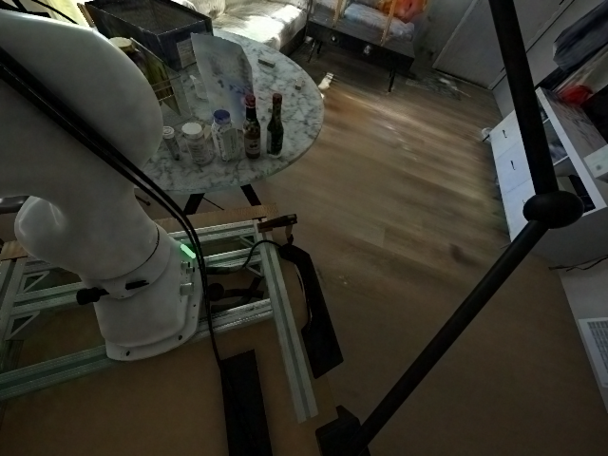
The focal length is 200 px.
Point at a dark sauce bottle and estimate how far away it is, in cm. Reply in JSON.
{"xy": [275, 139], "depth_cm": 59.1}
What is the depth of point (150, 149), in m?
0.19
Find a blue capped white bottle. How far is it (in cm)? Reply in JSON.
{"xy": [224, 152], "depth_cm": 57.4}
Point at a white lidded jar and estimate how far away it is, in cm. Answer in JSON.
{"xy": [199, 155], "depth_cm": 56.3}
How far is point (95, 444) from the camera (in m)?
0.32
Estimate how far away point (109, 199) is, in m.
0.20
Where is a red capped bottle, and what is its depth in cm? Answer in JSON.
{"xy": [252, 142], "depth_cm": 58.1}
